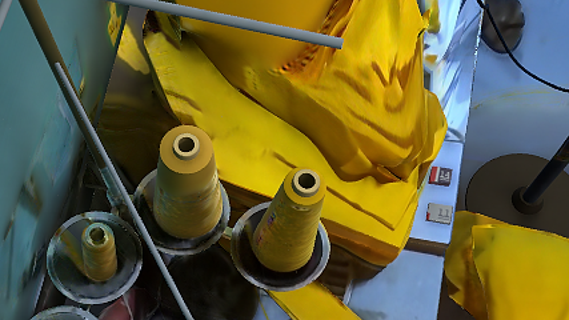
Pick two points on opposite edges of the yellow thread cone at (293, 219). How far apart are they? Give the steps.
Physical size: about 6.1 cm
Edge pixels: (267, 206), (317, 231)
Apparent size = sqrt((317 - 267)^2 + (231 - 206)^2) = 56 px
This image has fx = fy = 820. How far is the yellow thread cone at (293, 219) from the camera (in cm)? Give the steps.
Depth = focal length * physical size / apparent size = 820 * 6.1 / 56 = 89.3 cm
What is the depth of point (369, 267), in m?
1.14
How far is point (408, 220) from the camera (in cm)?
102.8
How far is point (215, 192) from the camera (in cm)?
94.1
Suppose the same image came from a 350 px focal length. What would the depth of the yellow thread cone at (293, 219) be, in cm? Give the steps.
Depth = focal length * physical size / apparent size = 350 * 6.1 / 56 = 38.1 cm
